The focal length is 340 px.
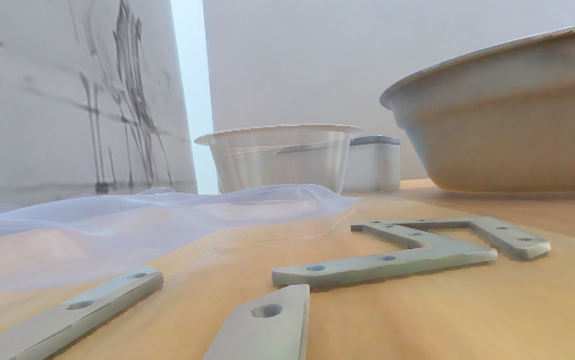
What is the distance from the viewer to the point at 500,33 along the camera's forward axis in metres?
0.50

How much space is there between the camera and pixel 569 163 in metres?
0.15

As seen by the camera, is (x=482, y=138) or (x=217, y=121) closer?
(x=482, y=138)

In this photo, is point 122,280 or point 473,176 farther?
point 473,176

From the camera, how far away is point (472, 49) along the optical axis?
502 mm

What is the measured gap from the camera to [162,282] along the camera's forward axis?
6.5cm

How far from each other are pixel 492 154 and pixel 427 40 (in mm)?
409

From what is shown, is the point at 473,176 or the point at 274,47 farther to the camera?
the point at 274,47

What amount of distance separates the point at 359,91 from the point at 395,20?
0.403ft

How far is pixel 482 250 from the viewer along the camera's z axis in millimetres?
62

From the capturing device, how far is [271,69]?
515 millimetres

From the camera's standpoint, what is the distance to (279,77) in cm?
51.5

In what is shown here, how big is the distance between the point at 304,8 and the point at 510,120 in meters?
0.43

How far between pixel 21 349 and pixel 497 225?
0.316ft

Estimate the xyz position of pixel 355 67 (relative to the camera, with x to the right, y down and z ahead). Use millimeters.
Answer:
(105, -172, 510)

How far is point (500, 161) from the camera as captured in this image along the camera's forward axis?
0.17 meters

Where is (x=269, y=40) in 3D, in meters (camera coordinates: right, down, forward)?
(-0.028, -0.212, 0.515)
